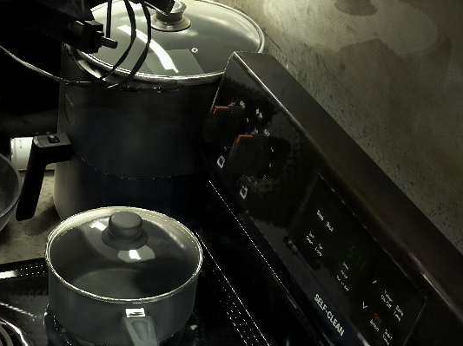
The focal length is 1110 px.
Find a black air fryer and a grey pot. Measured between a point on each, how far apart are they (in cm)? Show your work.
Black air fryer: at (74, 197), depth ≈ 157.3 cm
Grey pot: at (136, 318), depth ≈ 126.8 cm
Difference across the image ≈ 16.7 cm
Depth difference = 157.3 - 126.8 = 30.5 cm
Total distance = sqrt(difference across the image^2 + depth difference^2) = sqrt(16.7^2 + 30.5^2) = 34.8 cm
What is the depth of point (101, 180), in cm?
150.5
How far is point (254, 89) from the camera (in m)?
1.365
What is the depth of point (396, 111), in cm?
127.0
